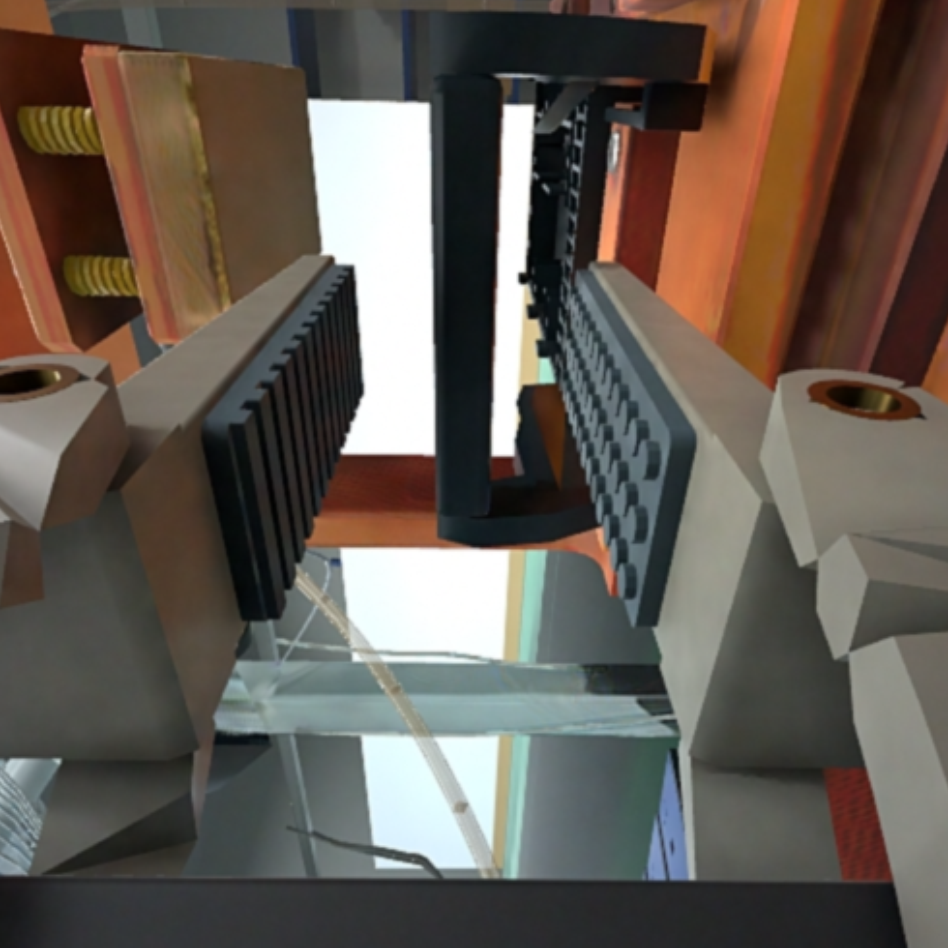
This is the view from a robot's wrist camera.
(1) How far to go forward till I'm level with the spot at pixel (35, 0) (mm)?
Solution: approximately 196mm
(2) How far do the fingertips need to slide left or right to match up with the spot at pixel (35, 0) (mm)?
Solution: 150mm to the left
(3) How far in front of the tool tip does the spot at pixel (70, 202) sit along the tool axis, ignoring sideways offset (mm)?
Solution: approximately 101mm
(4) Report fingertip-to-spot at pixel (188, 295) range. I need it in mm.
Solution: approximately 111mm
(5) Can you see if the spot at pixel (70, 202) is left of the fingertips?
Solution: yep
